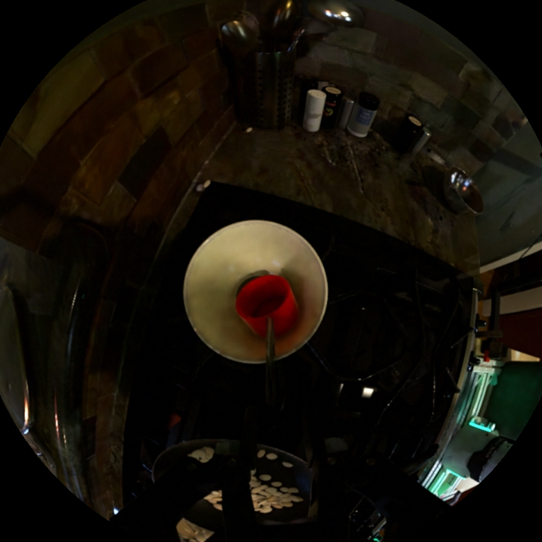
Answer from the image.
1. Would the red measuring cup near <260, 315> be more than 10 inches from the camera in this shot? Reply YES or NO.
NO
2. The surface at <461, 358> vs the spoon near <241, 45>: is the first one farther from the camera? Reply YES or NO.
YES
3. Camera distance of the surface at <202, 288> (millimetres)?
The depth is 179 millimetres.
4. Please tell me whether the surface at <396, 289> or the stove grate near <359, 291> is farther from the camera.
The surface at <396, 289> is the farther one.
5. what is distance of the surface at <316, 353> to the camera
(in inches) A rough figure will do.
The camera is 8 inches from the surface at <316, 353>.
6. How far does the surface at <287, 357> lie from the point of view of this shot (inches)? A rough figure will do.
It's roughly 10 inches from the lens.
